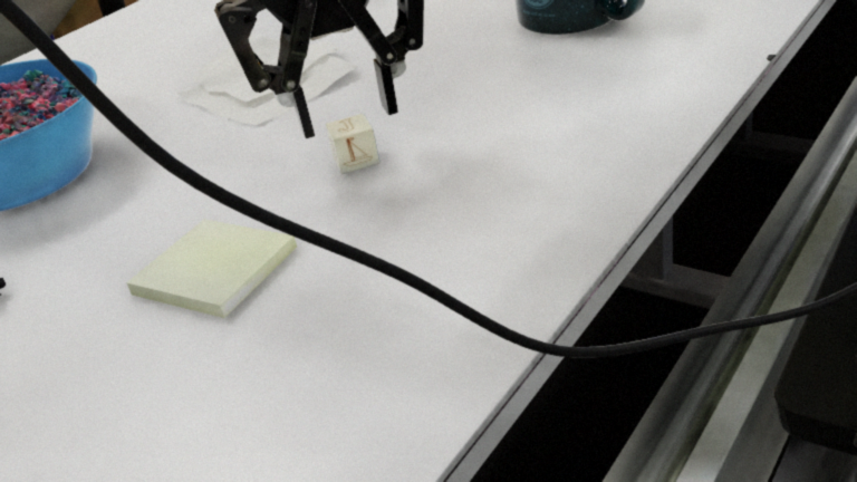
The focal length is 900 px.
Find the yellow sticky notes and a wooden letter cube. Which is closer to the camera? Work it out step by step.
Yellow sticky notes: at (212, 275), depth ≈ 55.3 cm
Wooden letter cube: at (350, 140), depth ≈ 64.2 cm
Depths: 55.3 < 64.2
Answer: yellow sticky notes
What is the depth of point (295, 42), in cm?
59.0
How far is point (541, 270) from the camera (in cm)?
52.3
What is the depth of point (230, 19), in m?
0.57
